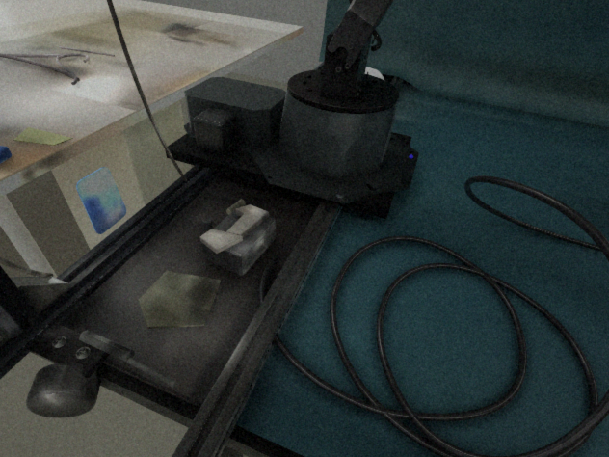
Can you see whether the surface at <50, 323> or the paper note near <47, 140> is farther from the camera? Answer in a sentence.
It's the paper note near <47, 140>.
Need depth of the surface at <391, 302> from the camera. Answer in a sentence.
It's roughly 0.291 m from the lens.
Range to the surface at <334, 157>? Answer in a sentence.
That's 0.365 m.
How far do you reckon the surface at <334, 157> is from the paper note near <47, 140>? Tell me briefly.
0.423 m
Checking: how far is the surface at <474, 367> from the surface at <513, 383>? Tell me briefly.
About 0.026 m apart.
